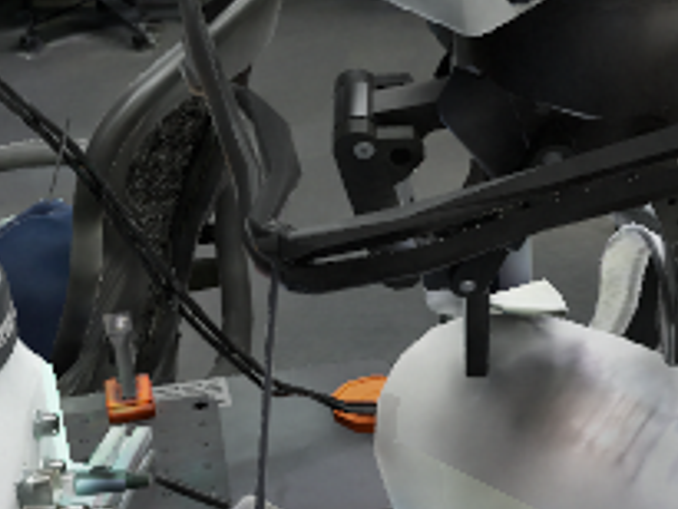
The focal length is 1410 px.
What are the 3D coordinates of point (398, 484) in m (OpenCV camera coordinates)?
(0.019, 0.072, 0.444)

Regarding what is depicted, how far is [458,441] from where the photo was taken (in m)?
0.43

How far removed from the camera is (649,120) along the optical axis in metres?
0.36

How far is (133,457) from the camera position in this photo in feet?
2.90

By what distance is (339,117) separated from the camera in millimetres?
366

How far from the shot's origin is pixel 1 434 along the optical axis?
0.74 m

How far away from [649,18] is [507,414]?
15.6cm

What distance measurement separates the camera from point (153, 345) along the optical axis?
1483 millimetres

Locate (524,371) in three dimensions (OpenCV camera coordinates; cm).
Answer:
(5.7, 3.6, 43.2)

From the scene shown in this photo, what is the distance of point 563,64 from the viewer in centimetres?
31.8

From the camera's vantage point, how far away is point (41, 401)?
2.623 ft

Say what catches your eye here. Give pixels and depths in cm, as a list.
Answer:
- white rounded shell [610, 454]: 40.3 cm
